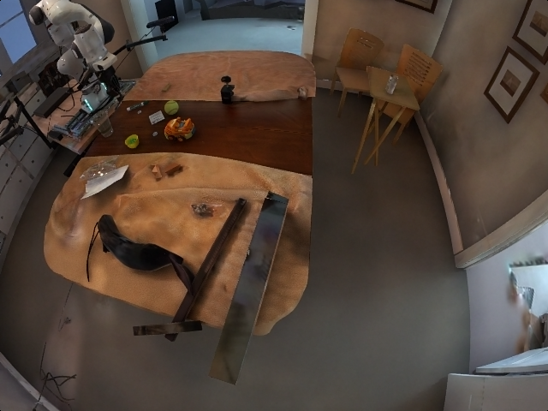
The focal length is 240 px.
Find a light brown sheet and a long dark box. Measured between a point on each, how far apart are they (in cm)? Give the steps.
Light brown sheet: pixel (202, 68), depth ≈ 113.1 cm
Long dark box: pixel (231, 358), depth ≈ 42.1 cm
Gap across the image ≈ 113.5 cm
Depth gap = 113.1 - 42.1 = 71.0 cm
Straight-line distance = √(gap across the image² + depth gap²) = √(113.5² + 71.0²) = 133.9 cm
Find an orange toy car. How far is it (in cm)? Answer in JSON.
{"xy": [184, 131], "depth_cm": 80.7}
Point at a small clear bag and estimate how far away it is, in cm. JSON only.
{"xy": [195, 208], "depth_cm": 66.2}
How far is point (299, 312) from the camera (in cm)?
121.9
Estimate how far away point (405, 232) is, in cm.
147.1
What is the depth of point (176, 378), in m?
0.992
